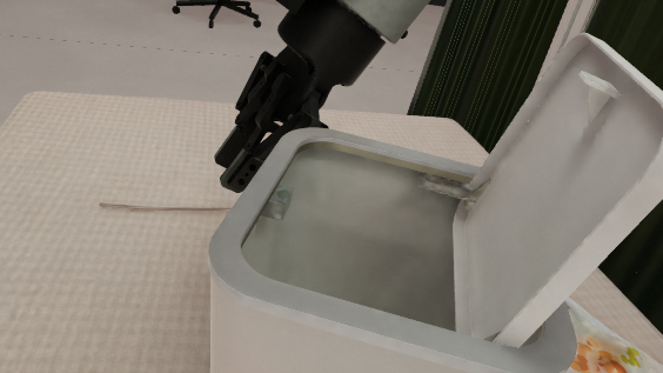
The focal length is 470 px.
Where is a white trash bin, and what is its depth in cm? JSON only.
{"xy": [517, 226], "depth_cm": 20.1}
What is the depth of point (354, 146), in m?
0.273
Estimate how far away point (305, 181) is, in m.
0.295
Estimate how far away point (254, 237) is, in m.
0.244
